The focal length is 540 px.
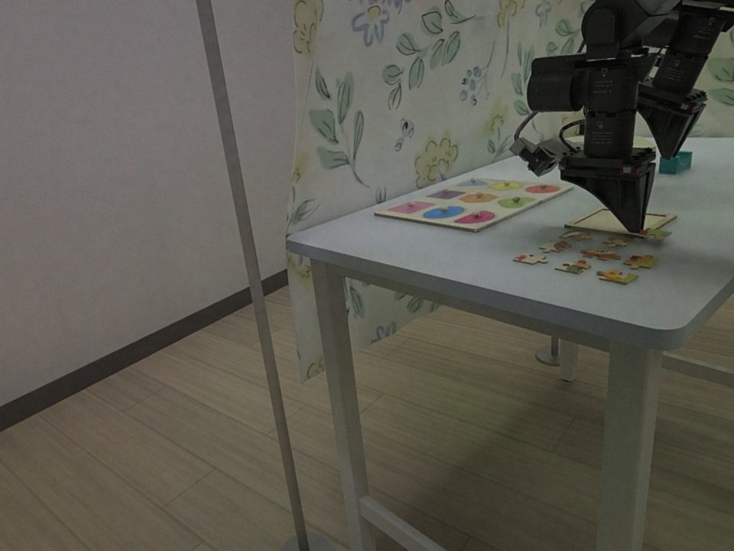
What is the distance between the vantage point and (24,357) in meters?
1.782

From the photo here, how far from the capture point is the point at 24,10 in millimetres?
1637

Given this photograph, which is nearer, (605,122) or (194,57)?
(605,122)

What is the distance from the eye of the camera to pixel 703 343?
1.897 m

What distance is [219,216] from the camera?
2360 mm

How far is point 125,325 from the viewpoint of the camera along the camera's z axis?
6.790 ft

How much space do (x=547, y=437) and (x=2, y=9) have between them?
2040mm

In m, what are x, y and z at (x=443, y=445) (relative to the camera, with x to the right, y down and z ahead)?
(0.206, 0.468, 1.515)

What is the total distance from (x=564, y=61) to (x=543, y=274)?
277mm

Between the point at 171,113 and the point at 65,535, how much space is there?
151.9 cm

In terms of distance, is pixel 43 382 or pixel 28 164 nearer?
pixel 28 164

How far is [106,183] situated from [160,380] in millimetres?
756

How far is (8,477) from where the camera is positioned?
152.5 cm

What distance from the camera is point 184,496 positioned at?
1402 millimetres

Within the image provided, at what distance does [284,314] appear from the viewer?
2.422 meters

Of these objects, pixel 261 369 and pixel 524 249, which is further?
pixel 261 369

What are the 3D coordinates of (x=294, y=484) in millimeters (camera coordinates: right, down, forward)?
(-151, 431, 1114)
